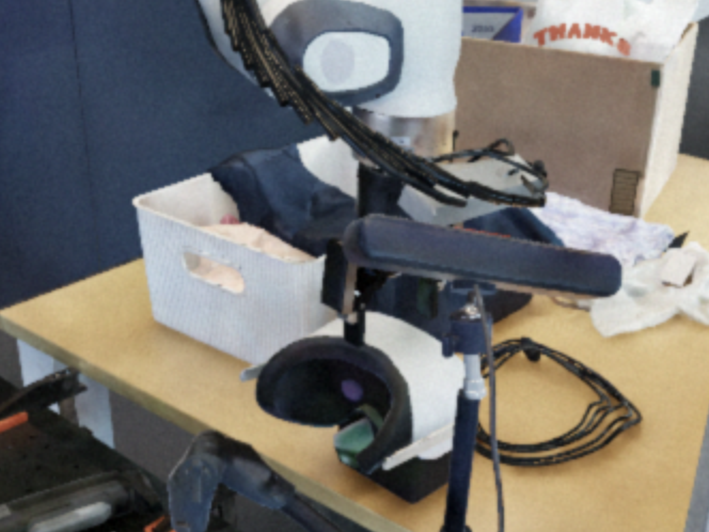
the point at <317, 274> / the white plastic bag @ <579, 28> distance: 72.7 centimetres
line length the point at <297, 479> to the point at <314, 443>: 5.5 centimetres
camera-to-white plastic bag @ <579, 28> distance: 160.3 centimetres
the point at <581, 454> / the point at <197, 428> distance: 41.3 centimetres
closest between the point at <697, 163> and the point at <314, 443>: the point at <314, 443>
depth of the point at <575, 268>: 62.7 centimetres
